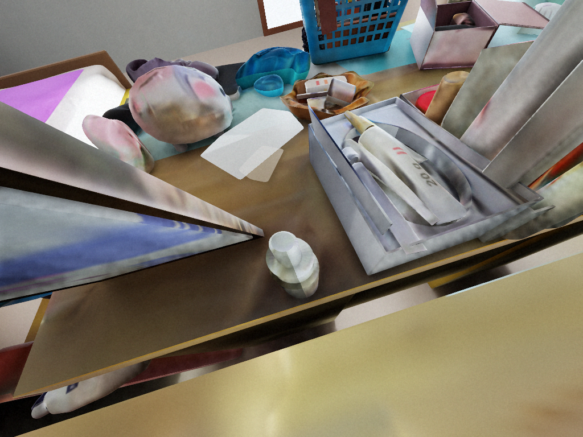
What's the as-the-crow-flies distance from the blue plastic basket at column 369, row 49 to the cream tube at column 373, row 166?
Options: 85 centimeters | 354 centimeters | 42 centimeters | 173 centimeters

42 centimeters

Relative to the camera, is the blue plastic basket at column 369, row 49 nearer than the slim grey carton at column 562, row 121?
Options: Yes | No

No

How far does the camera sit from pixel column 379, row 11?
Options: 22 centimeters | 38 centimeters

38 centimeters

Do you think the flat white sheet at column 253, row 146 or the cream tube at column 373, row 166 is closer to the camera?
Options: the flat white sheet | the cream tube

the cream tube

depth from camera for pixel column 262, row 320
Options: 21 centimeters | 13 centimeters | 9 centimeters

21 centimeters

